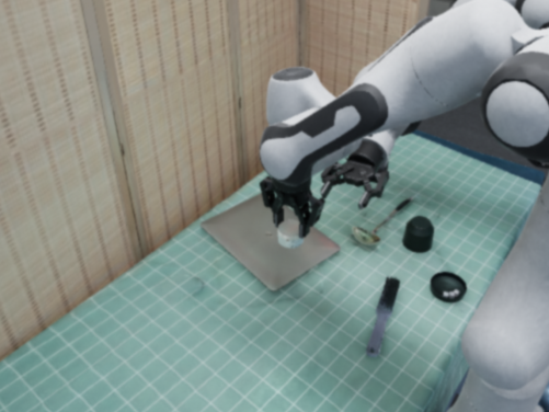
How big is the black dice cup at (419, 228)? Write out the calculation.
Actual size ≈ 8.9 cm
Edge pixels: (414, 251), (423, 216)
Size in the image = √((423 − 414)² + (251 − 216)²) = 36 px
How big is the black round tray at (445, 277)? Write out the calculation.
Actual size ≈ 8.6 cm
Edge pixels: (429, 287), (466, 287)
Size in the image = 466 − 429 = 37 px
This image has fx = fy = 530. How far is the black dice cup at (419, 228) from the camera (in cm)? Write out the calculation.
Depth = focal length × actual size ÷ size in the image = 530 × 8.9 ÷ 36 = 131.0 cm
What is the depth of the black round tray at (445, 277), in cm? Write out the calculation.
Depth = focal length × actual size ÷ size in the image = 530 × 8.6 ÷ 37 = 123.2 cm
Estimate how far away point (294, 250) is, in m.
1.286
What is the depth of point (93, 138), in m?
1.132
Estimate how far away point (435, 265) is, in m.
1.293
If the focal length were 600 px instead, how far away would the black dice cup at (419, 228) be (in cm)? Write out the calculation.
Depth = focal length × actual size ÷ size in the image = 600 × 8.9 ÷ 36 = 148.3 cm
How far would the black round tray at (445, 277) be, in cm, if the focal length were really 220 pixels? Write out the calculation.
Depth = focal length × actual size ÷ size in the image = 220 × 8.6 ÷ 37 = 51.1 cm
